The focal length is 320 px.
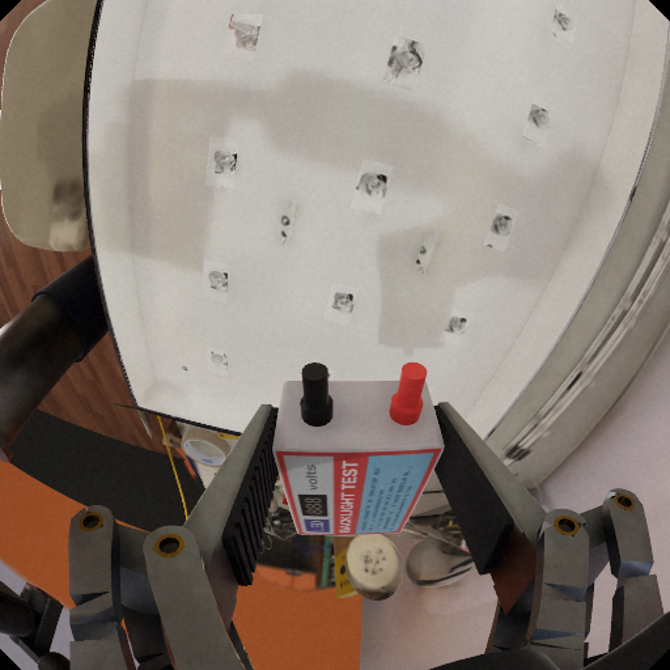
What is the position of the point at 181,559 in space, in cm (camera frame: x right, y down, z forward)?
(-2.6, 3.8, 4.0)

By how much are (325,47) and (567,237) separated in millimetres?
287

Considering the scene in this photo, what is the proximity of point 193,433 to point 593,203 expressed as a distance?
2.031ft

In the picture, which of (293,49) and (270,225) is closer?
(293,49)

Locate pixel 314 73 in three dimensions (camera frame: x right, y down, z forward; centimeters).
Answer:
(-1.5, -19.9, 18.4)

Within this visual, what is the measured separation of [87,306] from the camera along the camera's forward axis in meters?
0.49

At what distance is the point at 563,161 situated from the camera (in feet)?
0.69

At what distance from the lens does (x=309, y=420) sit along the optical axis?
99 mm

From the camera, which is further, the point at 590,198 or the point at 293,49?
the point at 590,198

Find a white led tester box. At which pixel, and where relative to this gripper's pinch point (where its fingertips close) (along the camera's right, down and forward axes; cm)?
[378, 463], offset (0.7, 0.8, -2.1)

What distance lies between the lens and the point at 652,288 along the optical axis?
27.2 cm

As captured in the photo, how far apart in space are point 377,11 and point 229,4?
0.12 metres

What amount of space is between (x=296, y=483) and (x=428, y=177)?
9.60 inches

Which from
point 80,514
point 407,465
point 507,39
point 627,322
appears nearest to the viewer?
point 80,514

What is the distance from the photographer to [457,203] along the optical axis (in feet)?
0.81

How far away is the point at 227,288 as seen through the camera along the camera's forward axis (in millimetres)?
303

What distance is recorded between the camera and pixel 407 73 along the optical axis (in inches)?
7.13

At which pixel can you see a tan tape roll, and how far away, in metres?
(215, 439), 0.465 metres

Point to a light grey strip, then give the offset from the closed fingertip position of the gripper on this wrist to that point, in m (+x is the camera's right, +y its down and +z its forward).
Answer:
[666,249], offset (0.430, -0.148, 0.120)

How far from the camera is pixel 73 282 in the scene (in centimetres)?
48.4
